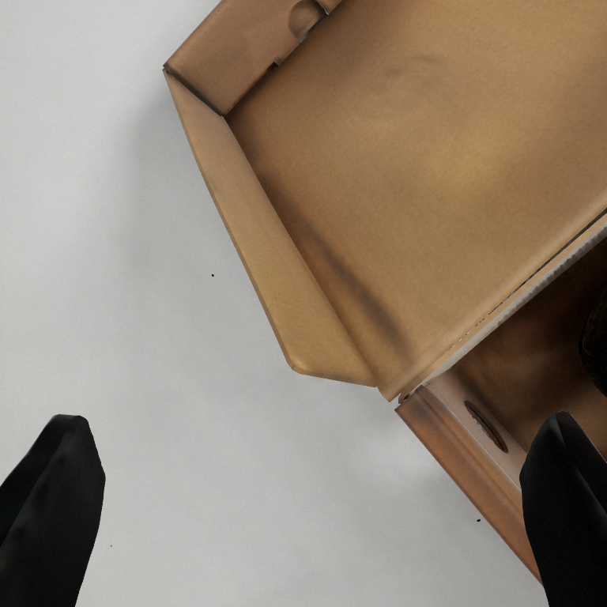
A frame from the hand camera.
Q: Give me the depth of the point at (21, 362). Tell me briefly.
A: Around 15.0 inches.
Q: what is distance between the point at (458, 298) and the point at (244, 378)
Tell me briefly.
A: It comes to 7.0 inches.
Q: Find the distance between the point at (297, 425) and the camera. Tell me briefly.
A: 13.0 inches from the camera.
Q: Quick one: the point at (6, 482) or the point at (255, 533), which is farther out from the camera? Tell me briefly.
A: The point at (255, 533) is further.
Q: is the point at (458, 298) closer than 14 inches to the camera
Return a boolean.
A: true
